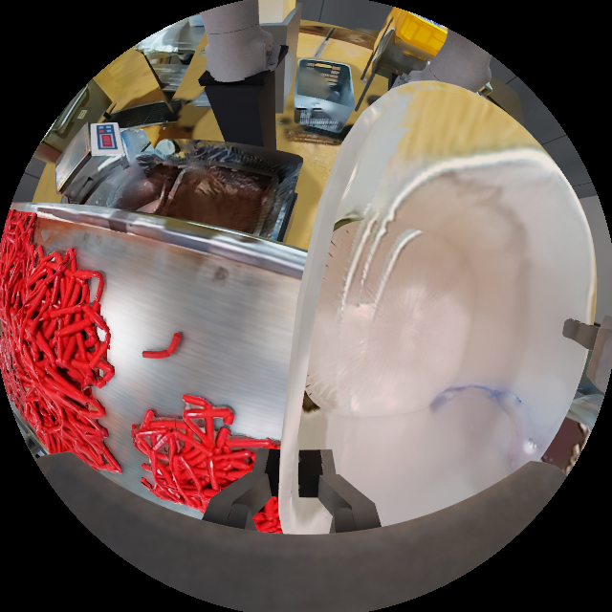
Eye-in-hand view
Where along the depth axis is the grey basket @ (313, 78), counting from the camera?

36.0 in

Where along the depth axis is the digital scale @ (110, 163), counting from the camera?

13.8 in

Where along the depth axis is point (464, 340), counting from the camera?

10.2 in

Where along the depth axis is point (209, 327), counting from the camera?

13.8 in

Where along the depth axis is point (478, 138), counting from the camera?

2.5 in

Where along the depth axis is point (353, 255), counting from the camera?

9.1 in

